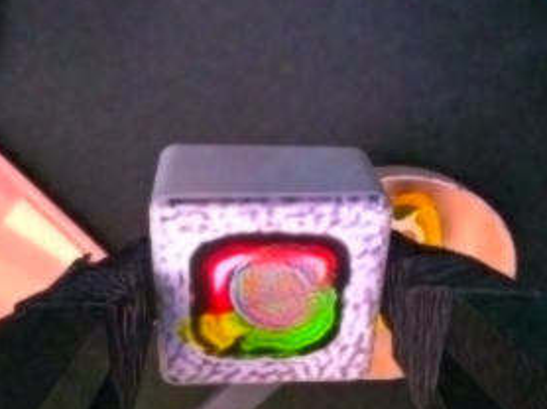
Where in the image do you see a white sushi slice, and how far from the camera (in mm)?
(239, 280), 96 mm

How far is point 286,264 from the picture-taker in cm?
9.6

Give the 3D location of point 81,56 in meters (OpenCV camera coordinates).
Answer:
(-0.087, -0.067, 0.259)

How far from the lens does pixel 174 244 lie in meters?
0.091

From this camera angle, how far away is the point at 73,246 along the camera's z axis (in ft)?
0.991

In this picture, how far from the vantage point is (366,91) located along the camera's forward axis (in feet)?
0.926

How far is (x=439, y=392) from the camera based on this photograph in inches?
3.49

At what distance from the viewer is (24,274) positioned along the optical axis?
30.7 centimetres

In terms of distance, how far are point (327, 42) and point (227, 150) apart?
7.07 inches

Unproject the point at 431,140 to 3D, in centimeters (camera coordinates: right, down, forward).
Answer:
(7.6, -3.2, 29.8)

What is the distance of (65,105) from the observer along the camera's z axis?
0.883 ft

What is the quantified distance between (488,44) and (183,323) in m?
0.231

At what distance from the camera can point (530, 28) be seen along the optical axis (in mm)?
277
